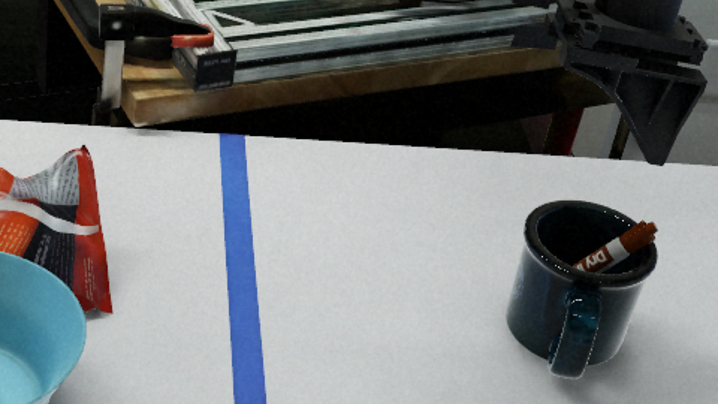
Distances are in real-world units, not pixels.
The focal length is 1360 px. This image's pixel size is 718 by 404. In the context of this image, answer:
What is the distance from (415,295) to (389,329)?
0.052 meters

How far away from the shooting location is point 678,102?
96.1 cm

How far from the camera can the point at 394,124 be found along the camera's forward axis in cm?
140.1

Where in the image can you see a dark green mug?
(554, 310)

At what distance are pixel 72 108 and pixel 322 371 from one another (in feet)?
4.286

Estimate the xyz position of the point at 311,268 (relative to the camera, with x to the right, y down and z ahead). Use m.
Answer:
(-0.039, 0.055, 1.117)

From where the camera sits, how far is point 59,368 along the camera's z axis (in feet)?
3.020

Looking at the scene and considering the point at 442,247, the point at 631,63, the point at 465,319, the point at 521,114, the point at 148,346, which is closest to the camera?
the point at 631,63

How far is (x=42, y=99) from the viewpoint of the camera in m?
2.223

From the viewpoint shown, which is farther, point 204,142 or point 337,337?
point 204,142

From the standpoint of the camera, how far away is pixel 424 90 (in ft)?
4.569

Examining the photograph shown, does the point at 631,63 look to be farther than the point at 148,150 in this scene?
No

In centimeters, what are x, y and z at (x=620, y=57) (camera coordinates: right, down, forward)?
(17.6, -9.7, 92.3)

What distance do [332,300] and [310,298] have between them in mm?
18

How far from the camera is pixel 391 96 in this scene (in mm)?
1376

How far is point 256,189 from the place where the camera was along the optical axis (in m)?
1.195

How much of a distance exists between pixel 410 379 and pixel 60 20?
1499 mm

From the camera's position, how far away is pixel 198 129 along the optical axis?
4.217 feet
